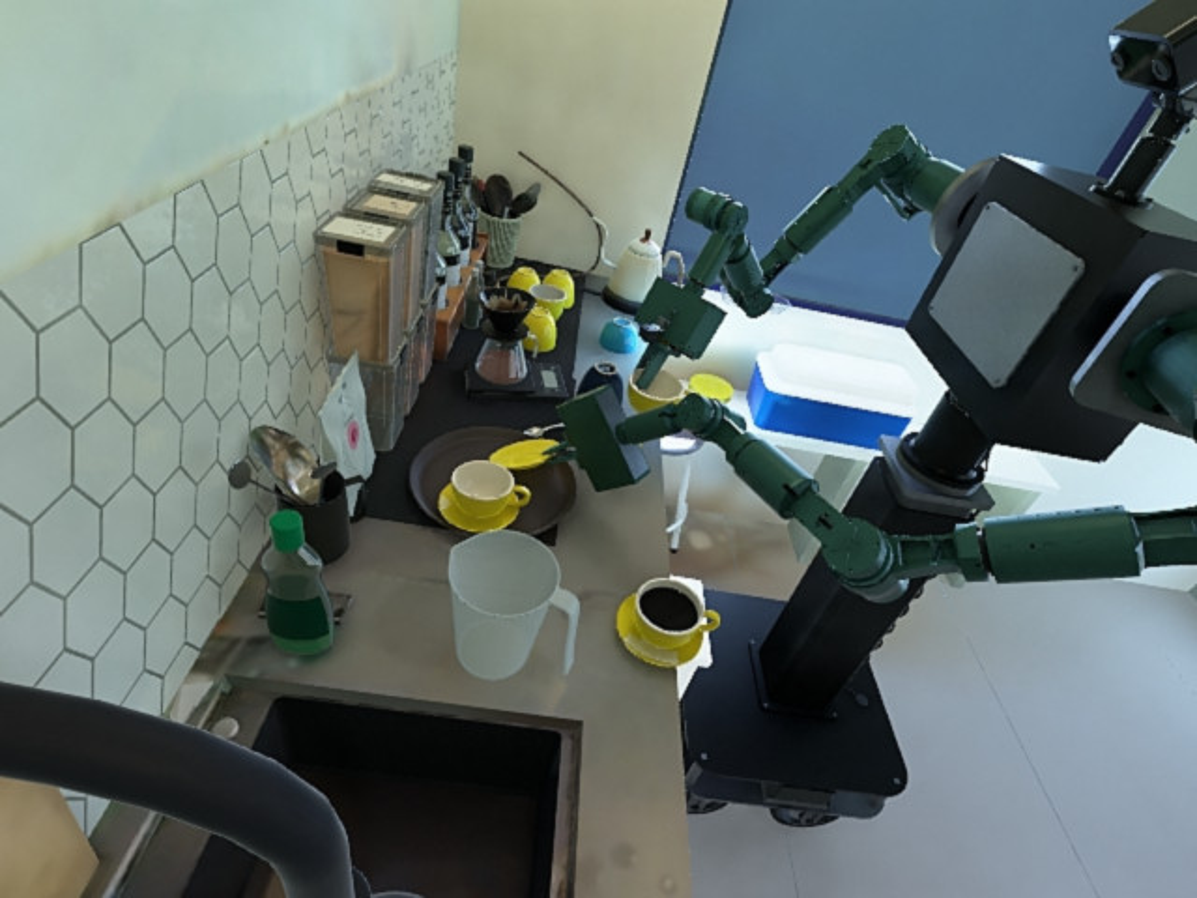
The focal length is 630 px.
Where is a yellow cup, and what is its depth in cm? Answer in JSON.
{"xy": [679, 618], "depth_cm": 86.3}
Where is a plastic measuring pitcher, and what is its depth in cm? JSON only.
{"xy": [507, 601], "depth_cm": 85.1}
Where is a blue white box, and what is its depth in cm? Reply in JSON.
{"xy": [823, 412], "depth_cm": 187.2}
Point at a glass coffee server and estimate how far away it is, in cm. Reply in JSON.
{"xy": [496, 356], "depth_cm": 123.0}
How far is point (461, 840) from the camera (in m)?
0.831
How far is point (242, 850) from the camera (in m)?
0.732
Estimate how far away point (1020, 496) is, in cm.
210.2
